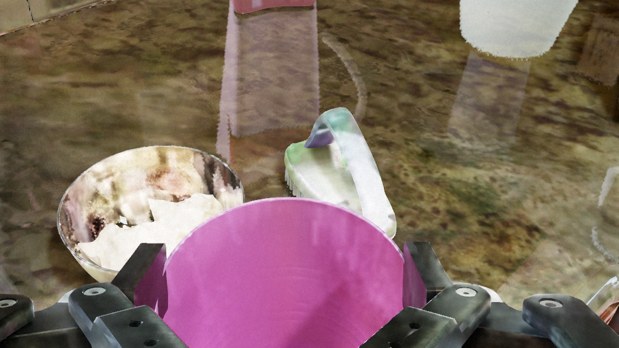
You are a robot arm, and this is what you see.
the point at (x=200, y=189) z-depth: 478 millimetres
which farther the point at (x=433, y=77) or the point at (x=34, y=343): the point at (x=433, y=77)
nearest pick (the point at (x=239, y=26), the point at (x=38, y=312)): the point at (x=38, y=312)
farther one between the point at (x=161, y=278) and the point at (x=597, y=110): the point at (x=597, y=110)
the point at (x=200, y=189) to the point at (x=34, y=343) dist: 337 millimetres
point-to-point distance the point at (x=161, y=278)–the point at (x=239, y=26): 579 millimetres
